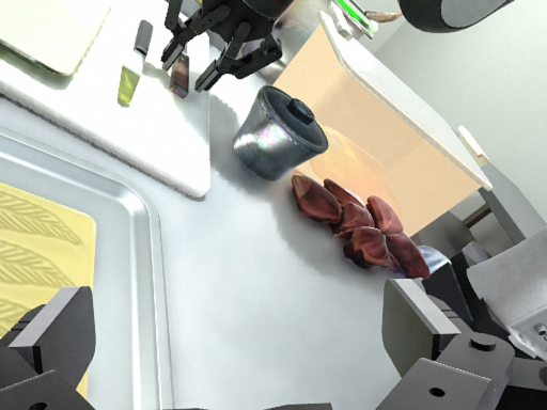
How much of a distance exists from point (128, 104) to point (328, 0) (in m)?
0.425

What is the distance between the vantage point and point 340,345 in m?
0.459

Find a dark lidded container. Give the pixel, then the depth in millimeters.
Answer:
(268,151), 549 millimeters

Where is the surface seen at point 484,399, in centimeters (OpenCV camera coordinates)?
(3.4, 3.2, 8.0)

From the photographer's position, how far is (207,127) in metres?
0.544

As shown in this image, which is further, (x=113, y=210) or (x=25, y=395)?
(x=113, y=210)

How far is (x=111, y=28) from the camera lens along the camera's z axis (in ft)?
1.785

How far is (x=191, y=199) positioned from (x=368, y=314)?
23.2 centimetres

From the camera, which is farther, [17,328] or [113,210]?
[113,210]

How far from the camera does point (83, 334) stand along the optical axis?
0.134 meters

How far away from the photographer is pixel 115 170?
0.406 m

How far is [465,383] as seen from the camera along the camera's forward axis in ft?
0.265

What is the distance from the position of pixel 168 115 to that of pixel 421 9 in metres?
0.257

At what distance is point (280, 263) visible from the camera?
48.4 centimetres

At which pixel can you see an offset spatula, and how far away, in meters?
[146, 28], 0.578 meters

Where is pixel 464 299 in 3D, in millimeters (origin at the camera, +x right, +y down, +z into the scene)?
(306, 152, 794)

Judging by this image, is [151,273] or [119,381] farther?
[151,273]

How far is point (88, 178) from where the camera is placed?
1.203ft

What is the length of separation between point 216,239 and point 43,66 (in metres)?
0.196
